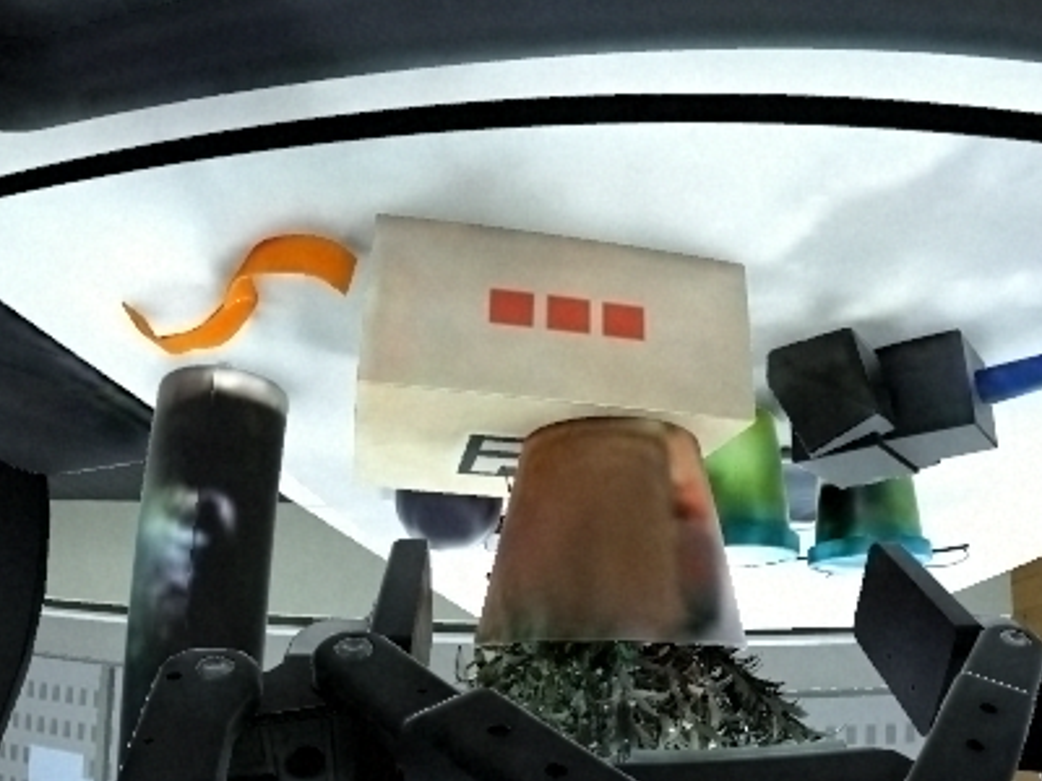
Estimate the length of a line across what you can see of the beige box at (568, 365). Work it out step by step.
True span ≈ 13.0 cm
Endpoints: (359, 348), (752, 381)
Span in the image = √((752 − 359)² + (381 − 348)²) = 394 px
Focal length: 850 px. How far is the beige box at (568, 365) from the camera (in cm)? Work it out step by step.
Distance from the camera = focal length × true span ÷ span in the image = 850 × 13.0 ÷ 394 = 28.0 cm
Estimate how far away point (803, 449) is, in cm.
36.1
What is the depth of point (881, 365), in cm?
34.6
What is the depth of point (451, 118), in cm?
22.7
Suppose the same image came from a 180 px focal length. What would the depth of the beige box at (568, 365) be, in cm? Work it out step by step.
Distance from the camera = focal length × true span ÷ span in the image = 180 × 13.0 ÷ 394 = 5.9 cm
